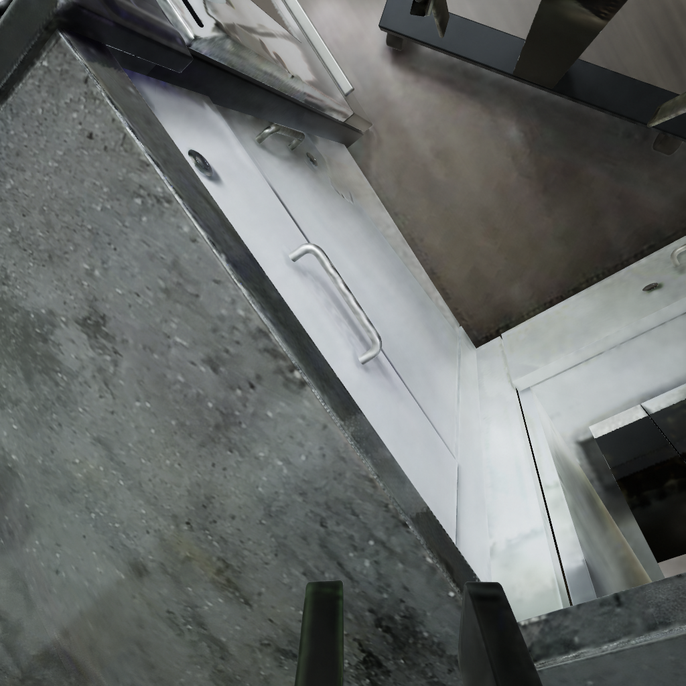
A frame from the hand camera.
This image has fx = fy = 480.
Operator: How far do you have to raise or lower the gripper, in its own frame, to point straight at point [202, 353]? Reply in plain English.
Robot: It's 13 millimeters down.
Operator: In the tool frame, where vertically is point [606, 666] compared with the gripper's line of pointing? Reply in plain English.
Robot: I'd say 191 millimeters down.
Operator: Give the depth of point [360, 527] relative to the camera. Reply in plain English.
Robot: I'd estimate 298 millimeters.
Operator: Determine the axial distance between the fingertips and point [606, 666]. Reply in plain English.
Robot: 137 millimeters.
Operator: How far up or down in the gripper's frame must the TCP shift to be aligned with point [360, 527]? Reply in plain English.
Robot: It's 120 millimeters down in the gripper's frame.
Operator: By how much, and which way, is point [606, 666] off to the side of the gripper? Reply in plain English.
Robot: About 146 millimeters right, I think.
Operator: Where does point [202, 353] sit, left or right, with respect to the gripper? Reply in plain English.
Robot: Left, that's it.
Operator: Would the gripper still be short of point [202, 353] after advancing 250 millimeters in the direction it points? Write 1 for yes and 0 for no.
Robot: 0
